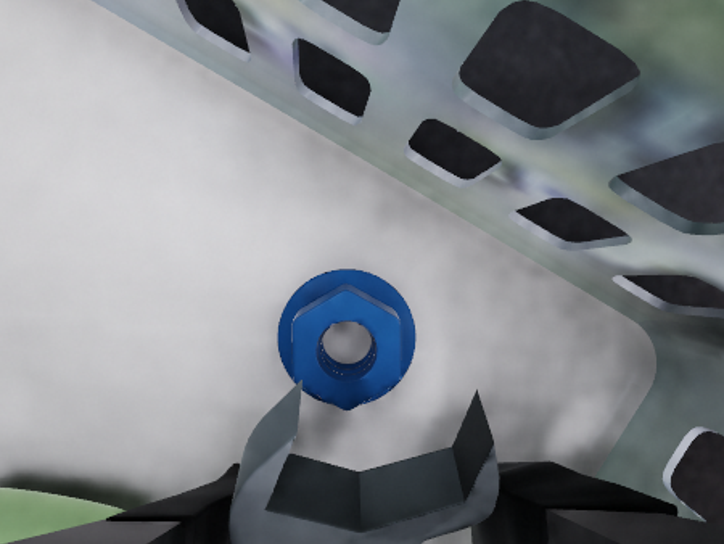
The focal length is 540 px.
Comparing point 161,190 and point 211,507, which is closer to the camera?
point 211,507

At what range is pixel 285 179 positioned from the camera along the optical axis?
0.127 metres

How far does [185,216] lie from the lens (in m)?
0.127

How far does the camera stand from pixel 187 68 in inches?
4.80

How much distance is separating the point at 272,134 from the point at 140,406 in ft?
0.240

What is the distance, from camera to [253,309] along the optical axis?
0.426 feet

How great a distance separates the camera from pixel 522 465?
0.263 ft

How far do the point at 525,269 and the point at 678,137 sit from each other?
7.4 centimetres

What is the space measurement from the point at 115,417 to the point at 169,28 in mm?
92

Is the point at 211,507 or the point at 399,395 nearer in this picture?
the point at 211,507

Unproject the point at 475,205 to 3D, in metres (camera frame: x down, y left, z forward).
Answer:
(-0.015, -0.024, 0.116)

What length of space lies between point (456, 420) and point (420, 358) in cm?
1.8

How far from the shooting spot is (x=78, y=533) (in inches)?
2.13

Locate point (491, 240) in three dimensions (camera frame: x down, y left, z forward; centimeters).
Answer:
(-0.8, -3.0, 12.7)

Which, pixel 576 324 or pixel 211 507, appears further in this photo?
pixel 576 324

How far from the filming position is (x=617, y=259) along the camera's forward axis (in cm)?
10.1

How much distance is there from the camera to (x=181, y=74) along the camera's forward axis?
123 mm
